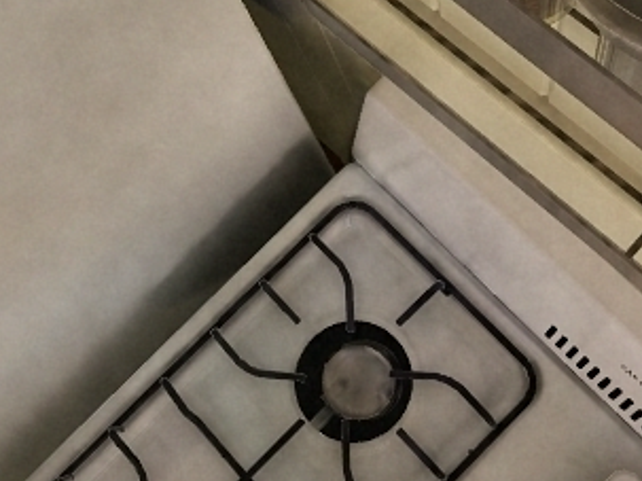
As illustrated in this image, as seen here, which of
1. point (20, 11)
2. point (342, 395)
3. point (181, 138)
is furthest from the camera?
point (342, 395)

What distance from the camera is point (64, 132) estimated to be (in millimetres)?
577

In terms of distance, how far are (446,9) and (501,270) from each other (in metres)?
0.28

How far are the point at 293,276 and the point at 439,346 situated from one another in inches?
5.58

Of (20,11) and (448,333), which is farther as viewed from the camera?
(448,333)

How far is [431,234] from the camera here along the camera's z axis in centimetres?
83.3

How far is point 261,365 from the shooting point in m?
0.86

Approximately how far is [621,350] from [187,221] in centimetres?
36.3

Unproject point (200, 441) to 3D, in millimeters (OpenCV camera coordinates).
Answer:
(-104, 172, 856)

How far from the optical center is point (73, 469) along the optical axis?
84.2 centimetres

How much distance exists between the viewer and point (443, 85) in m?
0.62

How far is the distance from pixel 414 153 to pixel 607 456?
0.28 m

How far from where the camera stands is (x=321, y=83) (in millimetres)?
1181

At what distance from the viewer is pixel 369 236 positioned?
2.836ft

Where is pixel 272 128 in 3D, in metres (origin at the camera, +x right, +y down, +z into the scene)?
(-0.041, -0.096, 0.814)

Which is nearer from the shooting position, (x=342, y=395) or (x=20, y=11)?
(x=20, y=11)

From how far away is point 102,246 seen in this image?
2.404 ft
